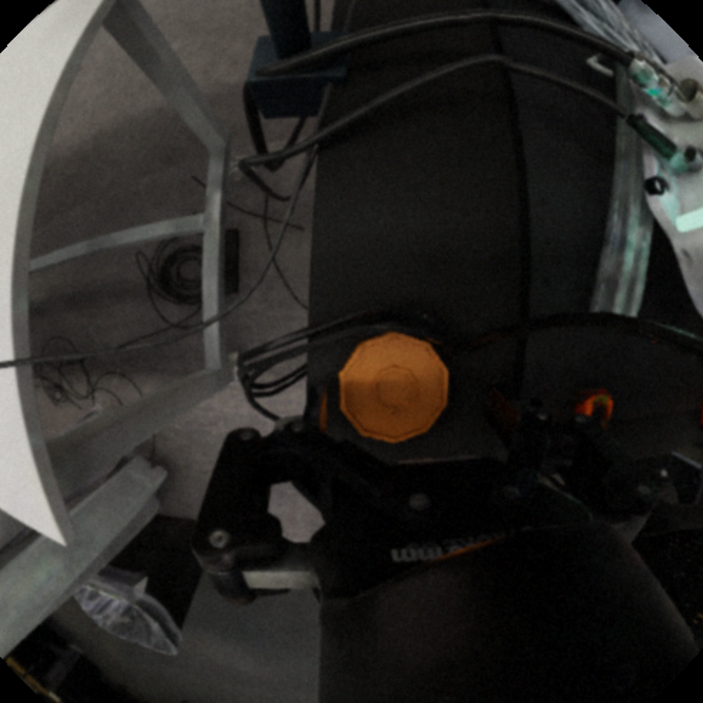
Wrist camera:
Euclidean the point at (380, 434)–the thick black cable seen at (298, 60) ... 23 cm.
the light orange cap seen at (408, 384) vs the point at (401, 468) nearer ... The point at (401, 468).
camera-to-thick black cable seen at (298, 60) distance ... 13 cm.
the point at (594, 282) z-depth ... 16 cm.
